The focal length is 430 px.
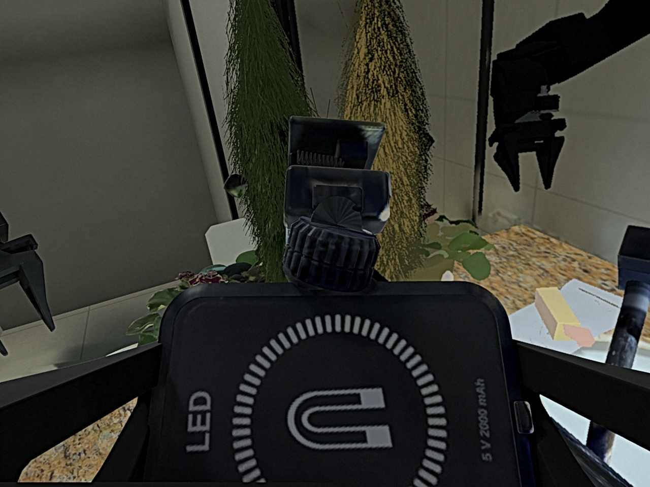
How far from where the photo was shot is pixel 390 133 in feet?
1.138

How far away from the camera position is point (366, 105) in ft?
1.218

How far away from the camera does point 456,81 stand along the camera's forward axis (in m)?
0.260

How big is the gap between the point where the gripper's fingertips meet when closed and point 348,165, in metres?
0.060

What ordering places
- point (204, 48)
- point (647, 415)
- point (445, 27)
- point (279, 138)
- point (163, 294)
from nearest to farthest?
point (647, 415) < point (445, 27) < point (279, 138) < point (163, 294) < point (204, 48)

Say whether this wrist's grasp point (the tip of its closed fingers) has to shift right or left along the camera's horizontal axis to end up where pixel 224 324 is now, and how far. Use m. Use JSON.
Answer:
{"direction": "left", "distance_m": 0.029}

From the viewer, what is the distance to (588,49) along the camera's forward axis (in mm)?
181

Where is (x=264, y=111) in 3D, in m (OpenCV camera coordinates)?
(-0.053, -0.117, 0.380)

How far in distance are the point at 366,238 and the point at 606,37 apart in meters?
0.147

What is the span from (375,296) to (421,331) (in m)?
0.015

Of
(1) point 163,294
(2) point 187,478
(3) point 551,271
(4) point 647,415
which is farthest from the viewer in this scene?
(1) point 163,294

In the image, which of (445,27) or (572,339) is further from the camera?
(445,27)

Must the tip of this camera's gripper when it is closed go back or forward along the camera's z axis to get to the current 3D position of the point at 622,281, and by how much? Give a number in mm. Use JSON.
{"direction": "forward", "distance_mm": 73}

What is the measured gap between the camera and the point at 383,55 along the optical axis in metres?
0.325

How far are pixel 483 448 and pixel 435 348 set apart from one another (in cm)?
2.4

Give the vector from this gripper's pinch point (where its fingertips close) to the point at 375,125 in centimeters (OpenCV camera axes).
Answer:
(1.2, -6.9, 0.7)

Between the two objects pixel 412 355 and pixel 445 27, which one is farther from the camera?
pixel 445 27

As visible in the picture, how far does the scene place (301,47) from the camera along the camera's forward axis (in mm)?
469

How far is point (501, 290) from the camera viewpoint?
0.274m

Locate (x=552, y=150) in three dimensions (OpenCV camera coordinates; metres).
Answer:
(0.112, -0.046, 0.211)

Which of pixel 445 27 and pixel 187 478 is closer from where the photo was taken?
pixel 187 478

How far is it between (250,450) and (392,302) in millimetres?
49

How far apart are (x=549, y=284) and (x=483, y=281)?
0.055m

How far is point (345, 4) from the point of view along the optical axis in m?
0.357

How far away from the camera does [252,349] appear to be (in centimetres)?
10.7

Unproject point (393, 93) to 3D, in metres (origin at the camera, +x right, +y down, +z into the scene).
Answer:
(0.052, -0.115, 0.327)

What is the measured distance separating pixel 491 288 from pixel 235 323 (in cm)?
21.9
